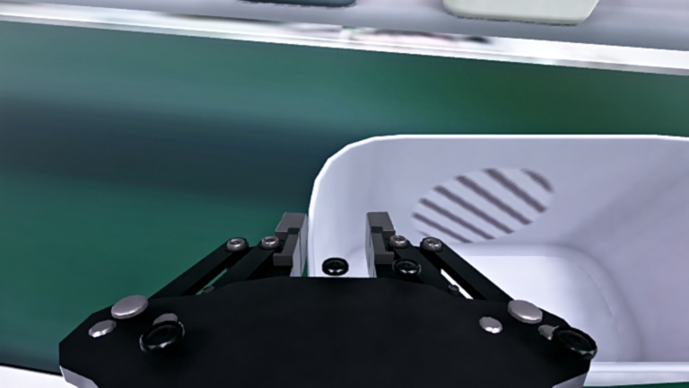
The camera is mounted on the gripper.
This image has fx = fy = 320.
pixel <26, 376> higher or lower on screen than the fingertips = lower
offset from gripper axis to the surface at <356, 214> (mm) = 11 to the right, 21 down
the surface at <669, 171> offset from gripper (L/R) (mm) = 174 to the right
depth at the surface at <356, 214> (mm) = 197
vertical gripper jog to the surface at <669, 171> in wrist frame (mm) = 12 up
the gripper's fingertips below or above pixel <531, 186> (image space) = below
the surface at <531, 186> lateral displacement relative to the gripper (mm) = 111 to the right
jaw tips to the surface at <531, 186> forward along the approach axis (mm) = 59
